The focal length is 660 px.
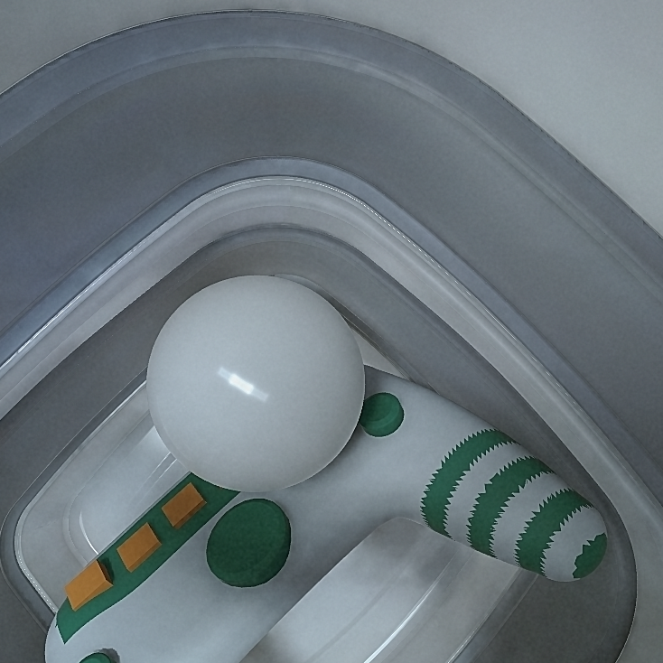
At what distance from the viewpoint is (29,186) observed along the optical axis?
11.8 centimetres

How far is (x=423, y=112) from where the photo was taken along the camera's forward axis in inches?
4.71

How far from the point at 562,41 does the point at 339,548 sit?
14.4 cm

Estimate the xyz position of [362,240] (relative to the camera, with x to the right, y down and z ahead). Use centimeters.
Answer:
(0.8, -2.4, 17.5)

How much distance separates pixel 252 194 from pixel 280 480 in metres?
0.072

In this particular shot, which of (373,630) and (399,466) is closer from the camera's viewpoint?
(399,466)

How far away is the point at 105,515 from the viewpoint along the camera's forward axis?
0.252 m

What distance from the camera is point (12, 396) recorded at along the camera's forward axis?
167 millimetres

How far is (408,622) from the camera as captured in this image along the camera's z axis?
0.841 ft

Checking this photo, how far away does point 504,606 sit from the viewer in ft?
0.750

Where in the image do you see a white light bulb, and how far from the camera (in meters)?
(266, 350), 0.157 meters

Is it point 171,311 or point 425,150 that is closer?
point 425,150

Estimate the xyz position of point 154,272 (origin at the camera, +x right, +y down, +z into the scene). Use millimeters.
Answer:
(-46, -15, 171)

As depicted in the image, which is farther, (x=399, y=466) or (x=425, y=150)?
(x=399, y=466)

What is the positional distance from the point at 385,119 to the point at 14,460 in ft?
0.484

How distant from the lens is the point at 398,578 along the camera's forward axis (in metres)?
0.258

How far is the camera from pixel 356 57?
113 millimetres

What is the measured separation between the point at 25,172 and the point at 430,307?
0.108 metres
